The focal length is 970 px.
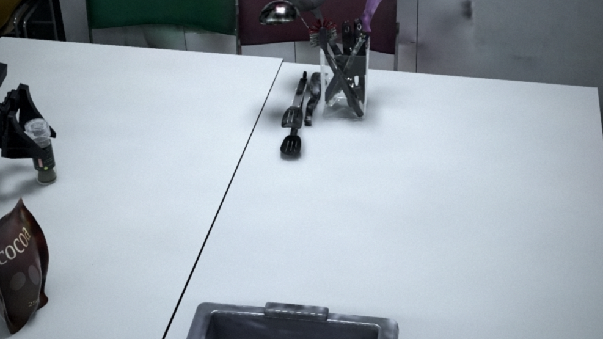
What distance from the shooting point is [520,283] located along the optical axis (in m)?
1.709

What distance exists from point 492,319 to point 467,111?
67.3 cm

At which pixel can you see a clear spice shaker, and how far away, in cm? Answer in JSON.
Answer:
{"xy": [44, 174], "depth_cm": 195.9}

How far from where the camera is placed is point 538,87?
2.267m

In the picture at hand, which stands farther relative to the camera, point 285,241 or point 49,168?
point 49,168

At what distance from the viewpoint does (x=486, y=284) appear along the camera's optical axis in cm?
170.9

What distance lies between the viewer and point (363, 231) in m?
1.837

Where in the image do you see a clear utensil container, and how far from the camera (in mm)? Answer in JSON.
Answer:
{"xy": [339, 88], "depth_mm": 2118}

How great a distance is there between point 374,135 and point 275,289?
535mm

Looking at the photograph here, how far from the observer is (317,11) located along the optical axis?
6.983 ft

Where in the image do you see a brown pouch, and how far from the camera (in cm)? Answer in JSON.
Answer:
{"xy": [19, 270], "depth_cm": 160.0}

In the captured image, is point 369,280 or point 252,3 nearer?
point 369,280

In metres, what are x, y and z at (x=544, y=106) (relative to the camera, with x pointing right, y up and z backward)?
(0.550, 0.143, -2.198)

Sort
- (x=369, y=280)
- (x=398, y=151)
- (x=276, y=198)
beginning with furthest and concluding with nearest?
(x=398, y=151) → (x=276, y=198) → (x=369, y=280)

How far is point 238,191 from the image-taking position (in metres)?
1.947

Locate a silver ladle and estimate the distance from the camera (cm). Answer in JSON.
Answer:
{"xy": [273, 10], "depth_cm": 202.3}

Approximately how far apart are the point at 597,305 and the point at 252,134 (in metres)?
0.826

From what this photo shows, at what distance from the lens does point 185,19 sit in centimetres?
304.5

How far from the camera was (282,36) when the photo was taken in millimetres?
2935

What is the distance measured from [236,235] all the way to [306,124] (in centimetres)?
40.3

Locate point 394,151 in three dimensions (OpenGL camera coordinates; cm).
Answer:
(19.7, 3.8, -205.6)
